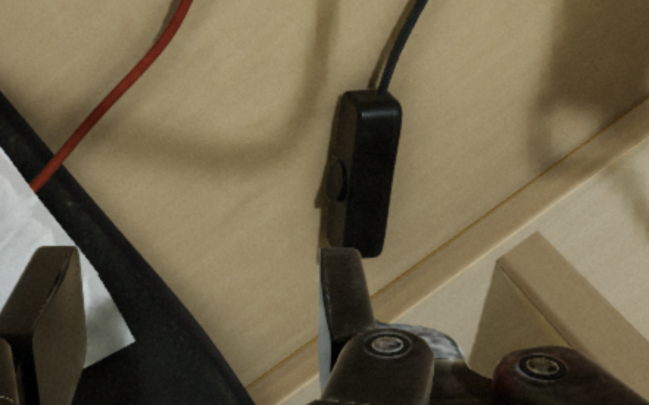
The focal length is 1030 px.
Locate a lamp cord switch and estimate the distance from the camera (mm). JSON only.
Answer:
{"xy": [356, 122], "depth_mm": 328}

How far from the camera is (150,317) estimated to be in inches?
13.91

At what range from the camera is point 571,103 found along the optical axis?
0.375 meters

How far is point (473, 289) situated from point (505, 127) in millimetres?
60

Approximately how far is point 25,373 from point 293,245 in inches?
8.92

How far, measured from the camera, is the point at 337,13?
12.91 inches

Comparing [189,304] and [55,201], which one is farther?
[189,304]

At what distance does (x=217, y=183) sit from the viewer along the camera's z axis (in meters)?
0.343

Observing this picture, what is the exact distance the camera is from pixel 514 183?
384 mm

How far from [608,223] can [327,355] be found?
261 mm

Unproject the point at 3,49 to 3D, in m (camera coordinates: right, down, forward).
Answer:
(-0.094, -0.045, 0.298)

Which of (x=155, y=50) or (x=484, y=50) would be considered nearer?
(x=155, y=50)

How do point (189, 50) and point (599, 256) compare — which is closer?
point (189, 50)

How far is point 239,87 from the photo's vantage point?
12.96 inches

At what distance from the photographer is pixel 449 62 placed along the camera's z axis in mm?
350

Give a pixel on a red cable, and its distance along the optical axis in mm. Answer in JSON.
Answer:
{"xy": [180, 13], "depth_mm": 295}

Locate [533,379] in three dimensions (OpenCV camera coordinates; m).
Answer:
(0.025, 0.022, 0.127)

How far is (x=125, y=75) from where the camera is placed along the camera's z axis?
0.306m
